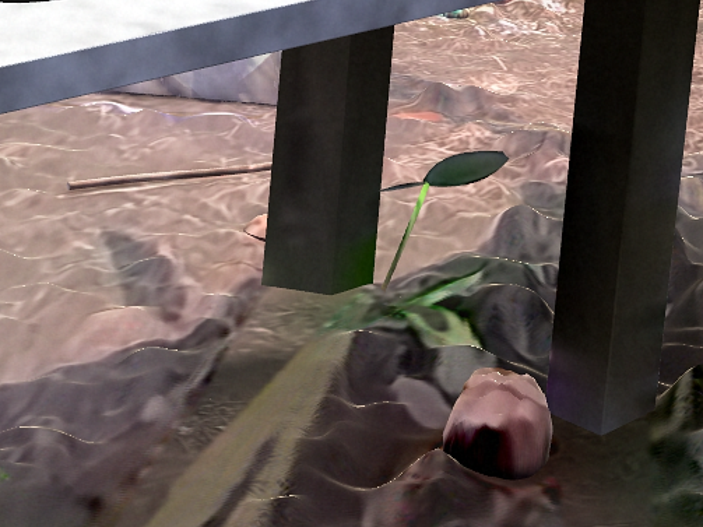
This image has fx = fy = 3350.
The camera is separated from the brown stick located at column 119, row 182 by 2.92 metres.
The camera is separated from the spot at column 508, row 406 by 2.49 metres.
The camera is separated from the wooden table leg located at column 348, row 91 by 2.68 metres.
